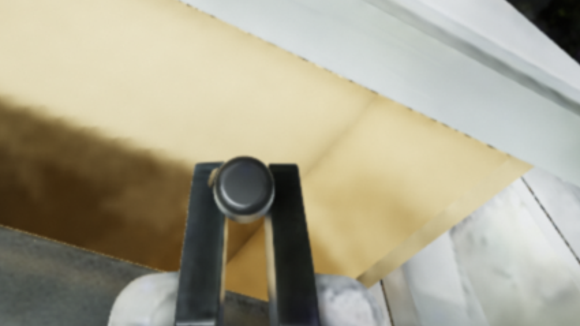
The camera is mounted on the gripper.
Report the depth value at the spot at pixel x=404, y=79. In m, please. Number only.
0.110
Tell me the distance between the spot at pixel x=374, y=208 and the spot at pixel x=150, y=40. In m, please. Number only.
0.152
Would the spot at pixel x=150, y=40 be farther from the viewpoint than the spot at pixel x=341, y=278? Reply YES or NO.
YES
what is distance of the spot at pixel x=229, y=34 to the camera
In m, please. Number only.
0.224
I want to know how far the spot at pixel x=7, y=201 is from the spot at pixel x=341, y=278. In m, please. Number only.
0.321
